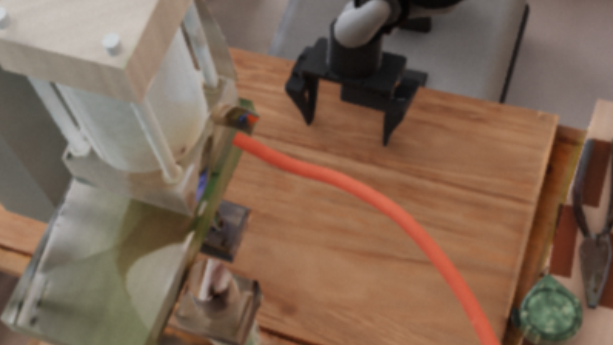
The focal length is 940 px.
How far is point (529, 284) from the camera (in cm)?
98.5
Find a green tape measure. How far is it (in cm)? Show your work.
Position in the image: (547, 307)
Opposite edges: (529, 340), (568, 291)
Apparent size = √((568 - 529)² + (340 - 291)²) = 63 px
Real size ≈ 6.1 cm
Depth = focal length × real size / apparent size = 940 × 6.1 / 63 = 91.0 cm
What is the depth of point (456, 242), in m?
1.008
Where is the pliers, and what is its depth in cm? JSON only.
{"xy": [598, 245], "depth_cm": 96.1}
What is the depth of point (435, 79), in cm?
183.5
